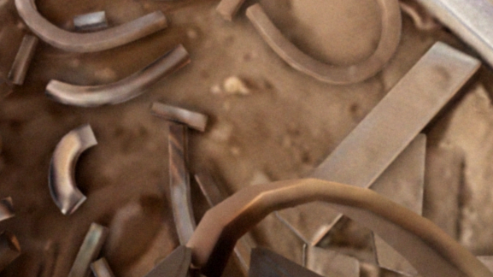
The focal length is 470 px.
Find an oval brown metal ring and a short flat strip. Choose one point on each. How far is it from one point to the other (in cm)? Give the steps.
Oval brown metal ring: pixel (432, 254), depth ≈ 9.2 cm
Short flat strip: pixel (366, 165), depth ≈ 24.4 cm
Difference in the image plane ≈ 4.2 cm
Depth difference = 24.4 - 9.2 = 15.2 cm
Distance = √(difference in the image plane² + depth difference²) = √(4.2² + 15.2²) = 15.8 cm
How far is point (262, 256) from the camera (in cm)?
9.2
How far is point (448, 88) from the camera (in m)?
0.253
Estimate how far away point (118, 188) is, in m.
0.256
